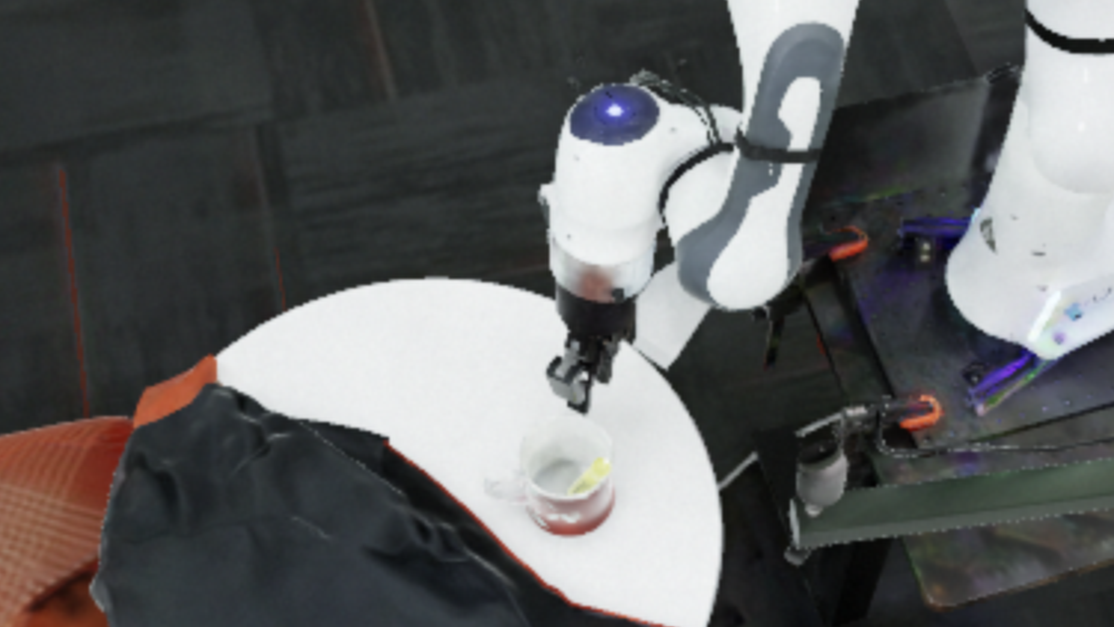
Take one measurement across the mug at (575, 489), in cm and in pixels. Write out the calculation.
True span ≈ 12.0 cm
Edge pixels: (523, 441), (607, 519)
Span in the image = √((607 − 523)² + (519 − 441)²) = 115 px
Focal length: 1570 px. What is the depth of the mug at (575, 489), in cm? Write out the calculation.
Distance = focal length × true span ÷ span in the image = 1570 × 12.0 ÷ 115 = 163.8 cm
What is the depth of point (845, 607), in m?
2.163
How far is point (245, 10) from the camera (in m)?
2.791
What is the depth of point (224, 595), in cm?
151.3
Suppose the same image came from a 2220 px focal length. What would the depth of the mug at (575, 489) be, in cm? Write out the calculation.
Distance = focal length × true span ÷ span in the image = 2220 × 12.0 ÷ 115 = 231.7 cm
